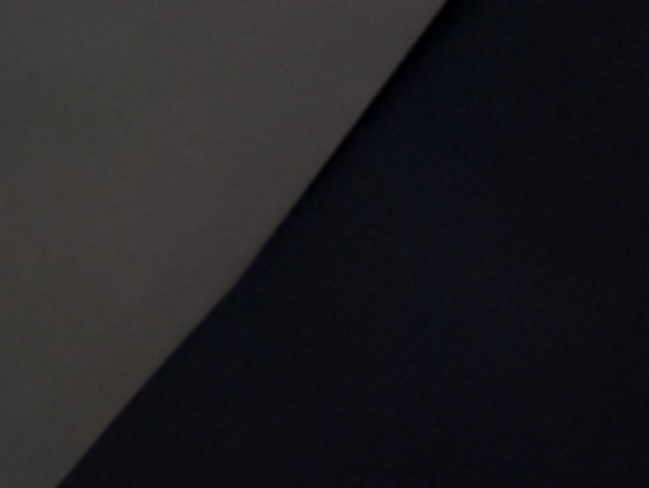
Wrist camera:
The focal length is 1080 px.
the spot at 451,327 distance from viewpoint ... 31.6 centimeters.
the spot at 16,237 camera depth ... 31.4 centimeters.
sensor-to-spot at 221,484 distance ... 29.5 centimeters.
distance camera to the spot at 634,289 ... 32.6 centimeters.
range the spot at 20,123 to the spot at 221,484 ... 12.6 centimeters.
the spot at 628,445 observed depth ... 30.9 centimeters.
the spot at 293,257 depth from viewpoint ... 31.9 centimeters.
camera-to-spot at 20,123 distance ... 32.6 centimeters.
